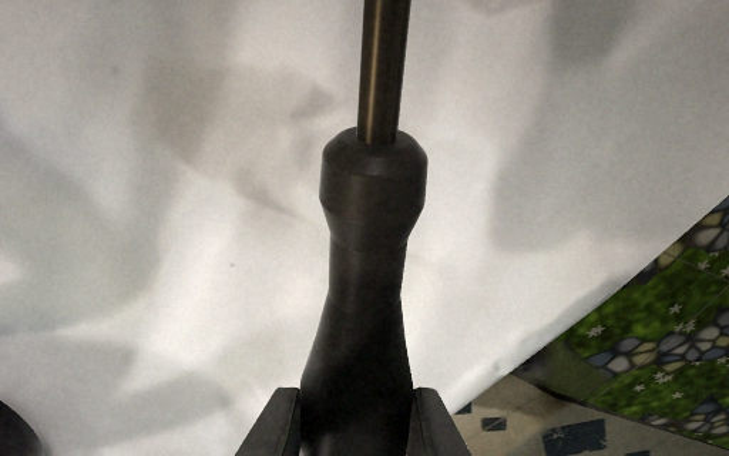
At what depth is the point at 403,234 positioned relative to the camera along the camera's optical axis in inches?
2.67

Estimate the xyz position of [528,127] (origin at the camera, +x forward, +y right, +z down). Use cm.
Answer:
(14.1, 5.0, -3.1)

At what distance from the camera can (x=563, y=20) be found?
0.12 metres

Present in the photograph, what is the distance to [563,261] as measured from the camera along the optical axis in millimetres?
173

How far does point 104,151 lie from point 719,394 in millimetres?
1265

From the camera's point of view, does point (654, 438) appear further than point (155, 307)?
Yes

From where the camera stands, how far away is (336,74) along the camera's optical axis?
13.2 centimetres

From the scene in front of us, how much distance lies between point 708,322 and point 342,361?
105.2 cm

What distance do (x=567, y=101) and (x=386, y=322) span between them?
0.10 m

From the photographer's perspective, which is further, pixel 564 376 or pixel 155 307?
pixel 564 376

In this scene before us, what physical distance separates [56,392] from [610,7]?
0.28 m

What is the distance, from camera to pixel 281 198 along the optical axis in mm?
157

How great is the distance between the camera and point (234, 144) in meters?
0.14

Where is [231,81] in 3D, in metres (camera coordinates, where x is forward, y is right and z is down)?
(0.134, -0.039, -0.042)

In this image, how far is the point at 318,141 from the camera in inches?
5.69

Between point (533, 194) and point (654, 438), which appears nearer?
point (533, 194)

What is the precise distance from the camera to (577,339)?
2.949 ft

